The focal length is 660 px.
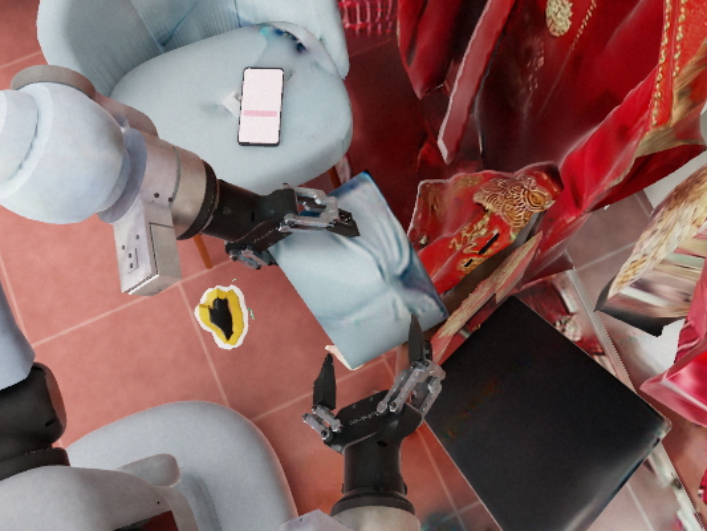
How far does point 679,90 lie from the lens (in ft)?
2.069

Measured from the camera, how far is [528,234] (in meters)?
1.029

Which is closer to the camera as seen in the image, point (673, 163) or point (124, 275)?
point (124, 275)

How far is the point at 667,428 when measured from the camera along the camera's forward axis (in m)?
1.242

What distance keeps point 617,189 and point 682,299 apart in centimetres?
21.5

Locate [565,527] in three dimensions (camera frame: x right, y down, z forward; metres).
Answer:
(0.385, 0.476, 1.197)

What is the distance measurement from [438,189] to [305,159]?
41.9cm

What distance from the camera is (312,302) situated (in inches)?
25.79

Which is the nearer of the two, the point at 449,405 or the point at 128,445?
the point at 449,405

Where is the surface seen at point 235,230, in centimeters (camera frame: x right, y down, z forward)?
(-10.1, -3.0, 56.8)

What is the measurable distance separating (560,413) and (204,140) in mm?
888

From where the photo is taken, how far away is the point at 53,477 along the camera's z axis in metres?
0.708

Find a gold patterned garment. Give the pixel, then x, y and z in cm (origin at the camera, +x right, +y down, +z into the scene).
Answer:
(679,262), at (36.3, -0.4, 73.1)

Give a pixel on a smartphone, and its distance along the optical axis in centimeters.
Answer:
(254,132), 135.9 centimeters

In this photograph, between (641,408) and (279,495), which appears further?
(279,495)

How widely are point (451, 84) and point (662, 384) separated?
691 mm

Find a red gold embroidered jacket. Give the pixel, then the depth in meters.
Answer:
[467,202], 0.926 meters

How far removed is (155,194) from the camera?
493mm

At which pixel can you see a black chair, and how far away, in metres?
[516,448], 1.236 metres

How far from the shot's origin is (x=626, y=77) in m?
0.831

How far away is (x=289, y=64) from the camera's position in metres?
1.410
